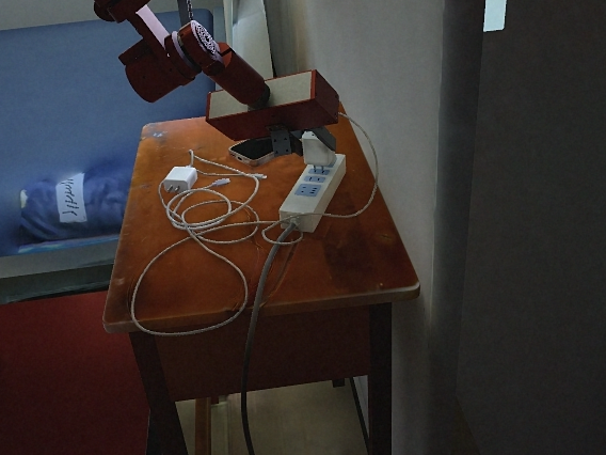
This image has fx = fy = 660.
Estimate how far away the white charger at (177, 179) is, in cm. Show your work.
Actual size ≈ 5.2 cm
Endpoints: (164, 179), (196, 179)
Size in pixels = 196 - 164 = 32 px
Distance from the camera = focal length * actual size / size in pixels = 660 * 5.2 / 32 = 107.2 cm
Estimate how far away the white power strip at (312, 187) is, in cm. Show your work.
Actual size ≈ 5.9 cm
Endpoints: (298, 178), (331, 199)
Size in pixels = sqrt((331 - 298)^2 + (199 - 178)^2) = 39 px
Distance from the camera = focal length * actual size / size in pixels = 660 * 5.9 / 39 = 99.8 cm
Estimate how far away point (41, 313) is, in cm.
162.0
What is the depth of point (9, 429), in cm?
132.0
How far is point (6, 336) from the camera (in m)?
1.557
